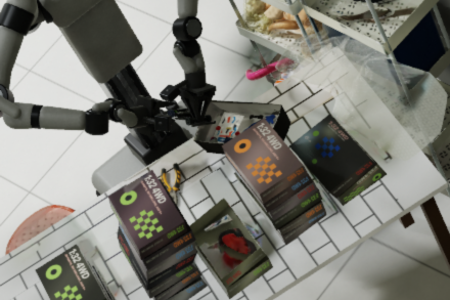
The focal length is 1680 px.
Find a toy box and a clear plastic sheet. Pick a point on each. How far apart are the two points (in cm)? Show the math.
Toy box: at (154, 214), depth ~ 425.9 cm
Clear plastic sheet: at (357, 70), depth ~ 464.1 cm
Gap across the image ~ 64.1 cm
Depth gap = 464.1 - 425.9 = 38.2 cm
Straight-line distance = sqrt(gap across the image**2 + depth gap**2) = sqrt(64.1**2 + 38.2**2) = 74.6 cm
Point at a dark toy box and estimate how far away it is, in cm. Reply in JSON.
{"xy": [65, 271], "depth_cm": 432.2}
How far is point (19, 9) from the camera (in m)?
4.483
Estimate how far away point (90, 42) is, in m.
4.775
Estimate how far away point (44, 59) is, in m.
6.119
